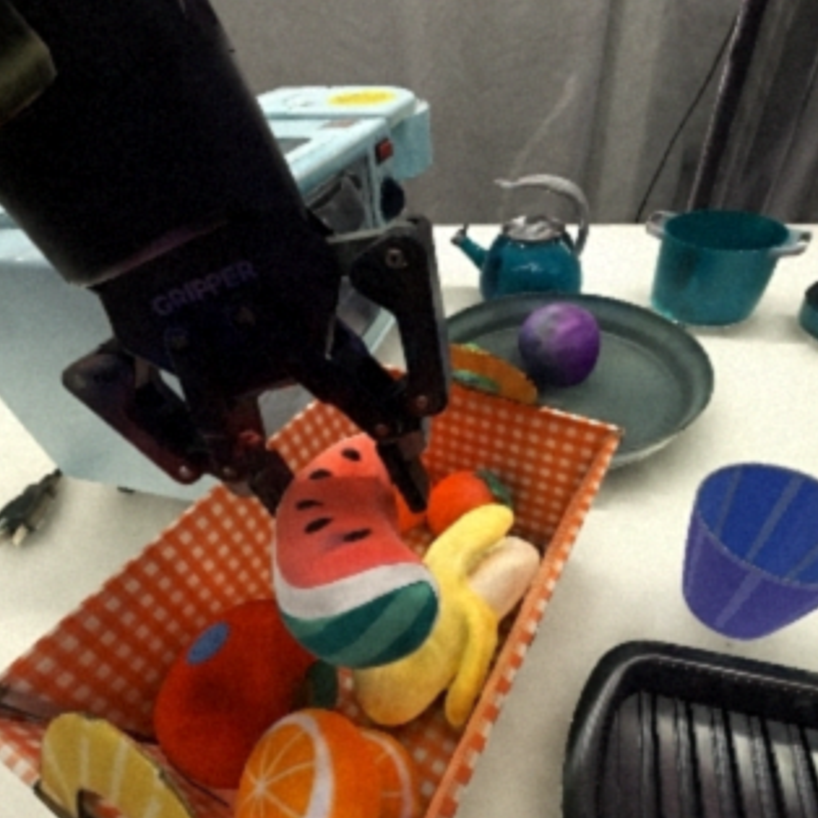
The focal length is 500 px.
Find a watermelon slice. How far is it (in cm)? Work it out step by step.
Location: (329, 537)
Edge pixels: (274, 593), (401, 537)
Size in the image = √((401 − 274)² + (593 − 537)²) = 139 px
Real size ≈ 4.5 cm
Depth = focal length × real size ÷ size in the image = 500 × 4.5 ÷ 139 = 16.2 cm
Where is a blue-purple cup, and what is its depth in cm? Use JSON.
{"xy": [748, 543], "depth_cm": 30.1}
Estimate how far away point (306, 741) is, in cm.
18.2
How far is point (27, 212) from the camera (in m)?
0.120
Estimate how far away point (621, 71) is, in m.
0.974
